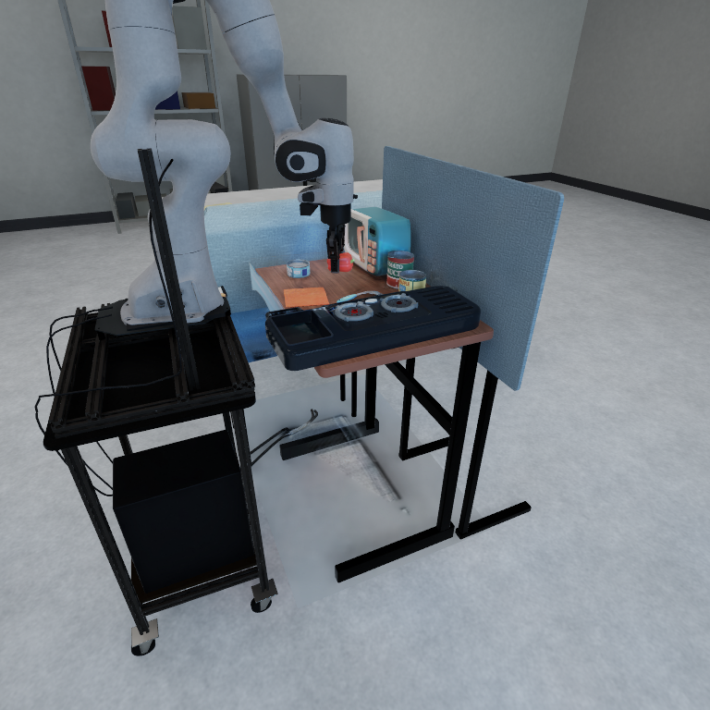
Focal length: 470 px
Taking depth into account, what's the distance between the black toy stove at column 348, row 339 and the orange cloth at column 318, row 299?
290 mm
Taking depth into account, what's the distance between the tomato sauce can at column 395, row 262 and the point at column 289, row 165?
354 mm
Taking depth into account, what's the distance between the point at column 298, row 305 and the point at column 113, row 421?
493 mm
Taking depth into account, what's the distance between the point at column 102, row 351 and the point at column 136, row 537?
404 mm
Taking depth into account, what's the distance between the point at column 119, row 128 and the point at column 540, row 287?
842 mm
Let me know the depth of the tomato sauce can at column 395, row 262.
1205 mm
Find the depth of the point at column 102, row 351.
955 mm
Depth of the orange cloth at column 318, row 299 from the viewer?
1177 mm
